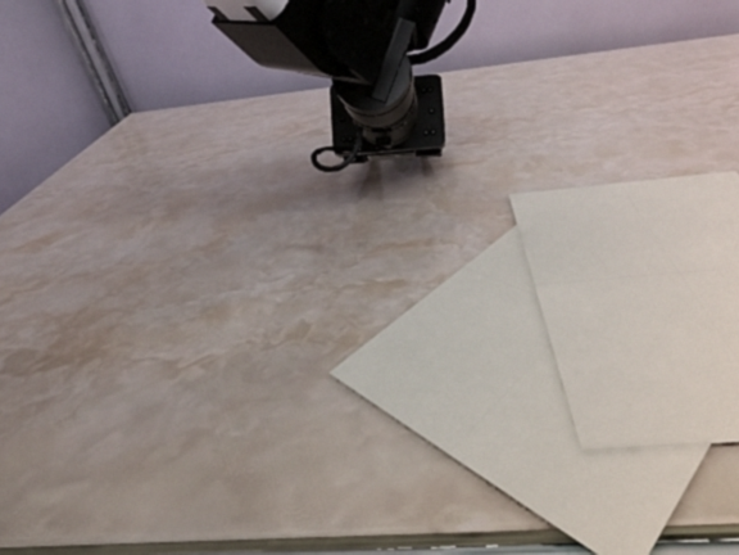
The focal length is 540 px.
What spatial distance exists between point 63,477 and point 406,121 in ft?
1.094

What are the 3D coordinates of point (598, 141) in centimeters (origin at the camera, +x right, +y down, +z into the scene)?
(22.7, -13.4, 52.0)

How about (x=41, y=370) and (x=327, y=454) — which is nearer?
(x=327, y=454)

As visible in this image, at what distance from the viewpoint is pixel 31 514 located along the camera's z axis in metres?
0.283

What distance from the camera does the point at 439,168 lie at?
530 mm

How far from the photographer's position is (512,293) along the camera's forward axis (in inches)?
13.91

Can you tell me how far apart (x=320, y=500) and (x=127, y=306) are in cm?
24.6

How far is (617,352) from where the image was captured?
0.293 meters

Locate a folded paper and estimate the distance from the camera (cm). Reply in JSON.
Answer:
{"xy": [459, 366], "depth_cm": 30.8}

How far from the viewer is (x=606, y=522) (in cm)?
22.1

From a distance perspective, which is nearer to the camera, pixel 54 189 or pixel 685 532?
pixel 685 532

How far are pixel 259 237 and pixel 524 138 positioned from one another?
0.957ft

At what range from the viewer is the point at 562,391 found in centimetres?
28.1

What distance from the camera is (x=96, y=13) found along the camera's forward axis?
84.8cm

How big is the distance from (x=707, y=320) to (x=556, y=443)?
0.418ft

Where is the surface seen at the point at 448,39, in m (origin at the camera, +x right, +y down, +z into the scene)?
(0.063, -0.190, 0.427)

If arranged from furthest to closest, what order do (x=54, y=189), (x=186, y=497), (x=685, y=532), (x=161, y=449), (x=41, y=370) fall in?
(x=54, y=189) > (x=41, y=370) > (x=161, y=449) > (x=186, y=497) > (x=685, y=532)

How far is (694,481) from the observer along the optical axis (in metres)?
0.231
